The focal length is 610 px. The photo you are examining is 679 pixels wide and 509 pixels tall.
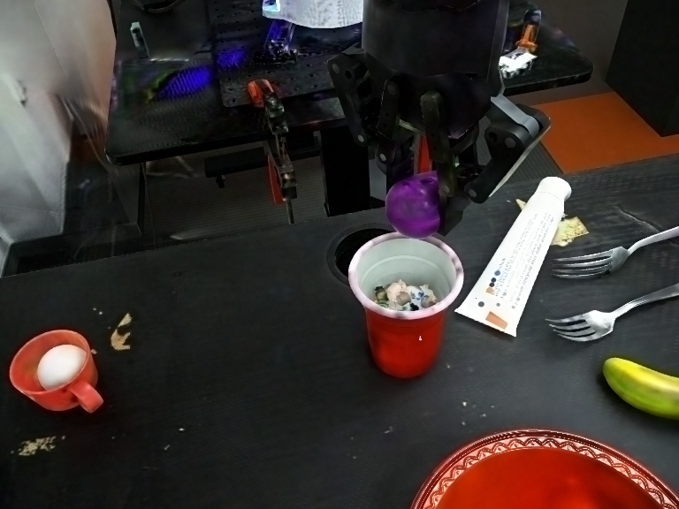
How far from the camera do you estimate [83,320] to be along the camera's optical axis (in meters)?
0.542

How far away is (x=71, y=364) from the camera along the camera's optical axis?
46.3 centimetres

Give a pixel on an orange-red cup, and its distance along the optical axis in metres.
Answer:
(47, 341), 0.484 metres

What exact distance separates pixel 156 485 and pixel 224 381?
9.2 cm

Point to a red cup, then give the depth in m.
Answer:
(388, 331), 0.432 m

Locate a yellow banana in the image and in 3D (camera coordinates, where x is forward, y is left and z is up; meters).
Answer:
(621,373), at (0.444, -0.207, -0.087)

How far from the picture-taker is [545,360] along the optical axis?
483 mm

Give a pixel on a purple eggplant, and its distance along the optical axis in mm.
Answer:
(415, 221), 383 mm

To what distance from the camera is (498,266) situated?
528 mm

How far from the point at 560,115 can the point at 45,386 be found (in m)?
1.856

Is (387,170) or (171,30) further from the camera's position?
(171,30)

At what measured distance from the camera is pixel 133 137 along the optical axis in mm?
714

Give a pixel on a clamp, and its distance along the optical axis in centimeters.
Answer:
(272, 103), 66.3 centimeters

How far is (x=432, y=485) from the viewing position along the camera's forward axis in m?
0.371

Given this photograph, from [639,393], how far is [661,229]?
20.7 centimetres

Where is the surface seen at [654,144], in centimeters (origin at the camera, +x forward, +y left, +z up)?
(183.3, -95.4, 33.3)

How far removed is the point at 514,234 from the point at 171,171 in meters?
1.534

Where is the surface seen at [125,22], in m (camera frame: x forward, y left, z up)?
(0.921, 0.325, 0.353)

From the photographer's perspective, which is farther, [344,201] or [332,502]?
[344,201]

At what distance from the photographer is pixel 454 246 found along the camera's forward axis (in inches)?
22.64

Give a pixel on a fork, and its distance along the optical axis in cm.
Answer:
[598,323], 50.1 cm

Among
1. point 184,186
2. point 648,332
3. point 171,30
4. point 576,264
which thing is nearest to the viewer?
point 648,332

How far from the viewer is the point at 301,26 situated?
84.5 cm
